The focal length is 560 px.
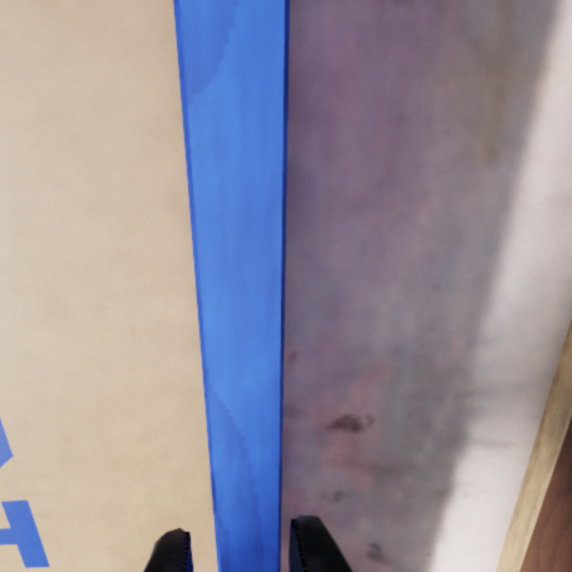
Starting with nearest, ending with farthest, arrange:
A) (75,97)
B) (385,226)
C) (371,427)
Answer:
(75,97) → (385,226) → (371,427)

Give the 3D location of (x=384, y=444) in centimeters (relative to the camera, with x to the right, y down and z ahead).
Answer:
(2.0, 3.2, 11.2)

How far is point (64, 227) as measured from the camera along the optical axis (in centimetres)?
7.6

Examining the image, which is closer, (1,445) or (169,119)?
(169,119)

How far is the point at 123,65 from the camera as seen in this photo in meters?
0.067

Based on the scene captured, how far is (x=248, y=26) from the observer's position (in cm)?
3.2

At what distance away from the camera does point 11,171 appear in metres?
0.072

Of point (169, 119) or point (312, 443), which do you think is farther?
point (312, 443)

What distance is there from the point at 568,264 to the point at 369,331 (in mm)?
35

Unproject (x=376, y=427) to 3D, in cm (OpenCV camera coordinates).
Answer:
(1.8, 2.8, 10.9)

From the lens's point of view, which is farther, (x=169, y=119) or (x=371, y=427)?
(x=371, y=427)

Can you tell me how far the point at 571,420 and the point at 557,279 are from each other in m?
0.026

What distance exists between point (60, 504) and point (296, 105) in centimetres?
8.2

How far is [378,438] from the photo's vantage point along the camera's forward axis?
4.36 inches

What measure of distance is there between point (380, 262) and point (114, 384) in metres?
0.047

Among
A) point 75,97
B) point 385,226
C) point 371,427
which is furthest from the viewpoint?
point 371,427

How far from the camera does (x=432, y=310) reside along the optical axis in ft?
0.319

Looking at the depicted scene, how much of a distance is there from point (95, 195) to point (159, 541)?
0.183ft

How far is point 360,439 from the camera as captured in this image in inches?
4.35

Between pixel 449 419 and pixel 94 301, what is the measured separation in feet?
0.233

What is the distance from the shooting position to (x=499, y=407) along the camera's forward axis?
109 millimetres

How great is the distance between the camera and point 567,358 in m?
0.101

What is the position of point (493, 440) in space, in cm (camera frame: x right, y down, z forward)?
(4.3, 3.2, 11.4)
